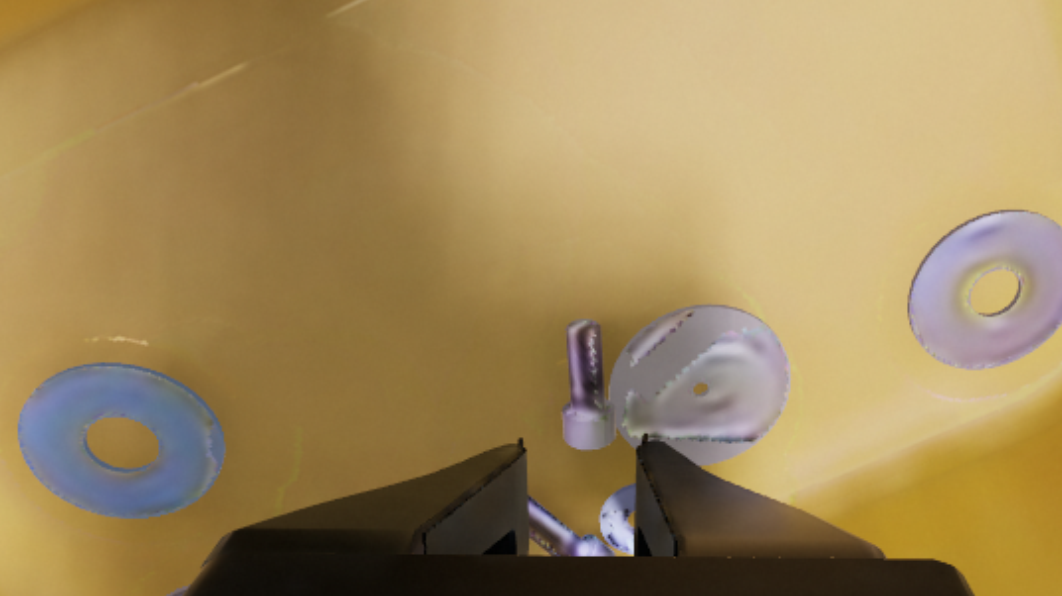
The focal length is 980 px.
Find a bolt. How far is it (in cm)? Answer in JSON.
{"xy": [595, 414], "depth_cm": 17.4}
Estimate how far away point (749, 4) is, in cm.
15.3
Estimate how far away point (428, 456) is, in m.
0.183
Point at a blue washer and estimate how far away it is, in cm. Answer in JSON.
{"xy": [193, 446], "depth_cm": 17.4}
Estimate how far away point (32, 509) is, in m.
0.178
